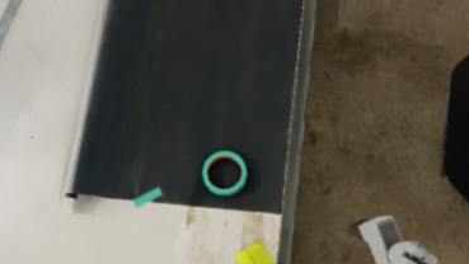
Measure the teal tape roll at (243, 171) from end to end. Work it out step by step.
Real span ≈ 9.7 cm
Edge pixels: (224, 151), (224, 195)
Apparent span = 195 − 151 = 44 px
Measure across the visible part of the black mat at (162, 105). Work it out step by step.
Real span ≈ 45.8 cm
Edge pixels: (82, 104), (292, 107)
Apparent span = √((292 − 82)² + (107 − 104)²) = 210 px
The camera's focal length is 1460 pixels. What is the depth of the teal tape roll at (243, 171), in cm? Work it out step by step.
Depth = focal length × real span / apparent span = 1460 × 9.7 / 44 = 321.9 cm
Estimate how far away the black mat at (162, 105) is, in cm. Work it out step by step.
Depth = focal length × real span / apparent span = 1460 × 45.8 / 210 = 318.4 cm
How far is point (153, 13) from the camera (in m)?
3.240
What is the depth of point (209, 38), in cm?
322.4
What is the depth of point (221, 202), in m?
3.157
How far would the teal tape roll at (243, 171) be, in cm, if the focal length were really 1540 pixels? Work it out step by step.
Depth = focal length × real span / apparent span = 1540 × 9.7 / 44 = 339.5 cm
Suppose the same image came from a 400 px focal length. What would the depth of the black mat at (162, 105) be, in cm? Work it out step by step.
Depth = focal length × real span / apparent span = 400 × 45.8 / 210 = 87.2 cm
